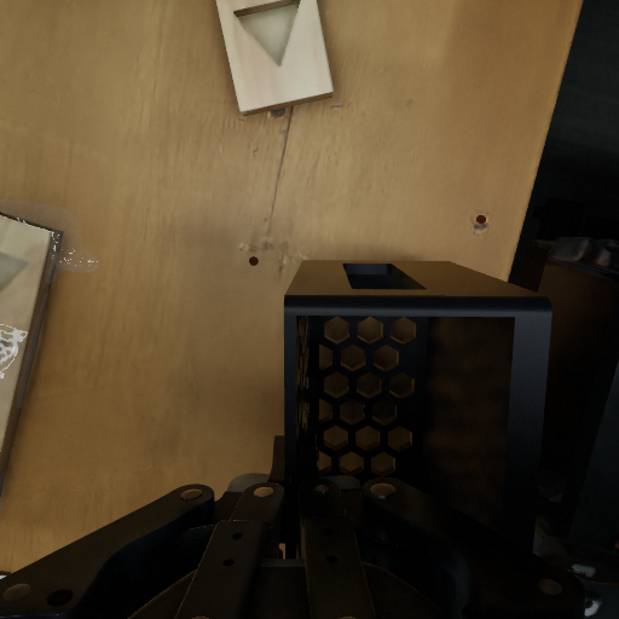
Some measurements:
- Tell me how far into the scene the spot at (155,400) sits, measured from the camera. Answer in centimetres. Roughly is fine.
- 33 cm
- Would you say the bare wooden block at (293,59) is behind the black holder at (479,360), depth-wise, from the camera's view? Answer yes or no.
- Yes
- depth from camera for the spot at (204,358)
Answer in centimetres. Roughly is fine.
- 33 cm
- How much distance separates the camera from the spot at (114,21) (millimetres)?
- 296 mm
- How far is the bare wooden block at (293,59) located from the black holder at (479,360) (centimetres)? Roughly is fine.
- 19 cm
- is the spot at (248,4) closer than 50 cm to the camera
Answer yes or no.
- Yes
